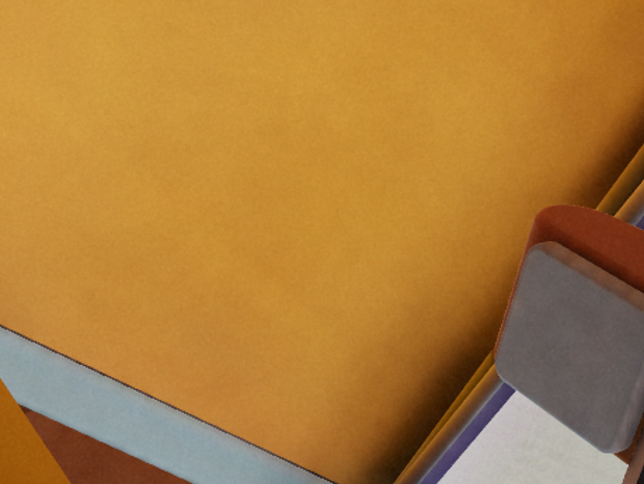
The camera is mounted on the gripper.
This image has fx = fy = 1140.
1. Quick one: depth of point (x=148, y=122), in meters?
approx. 0.213m
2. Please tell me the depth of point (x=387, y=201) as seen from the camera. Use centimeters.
approx. 22.0cm
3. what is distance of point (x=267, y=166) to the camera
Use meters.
approx. 0.217m
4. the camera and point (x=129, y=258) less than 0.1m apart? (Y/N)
N
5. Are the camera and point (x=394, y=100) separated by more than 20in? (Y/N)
N
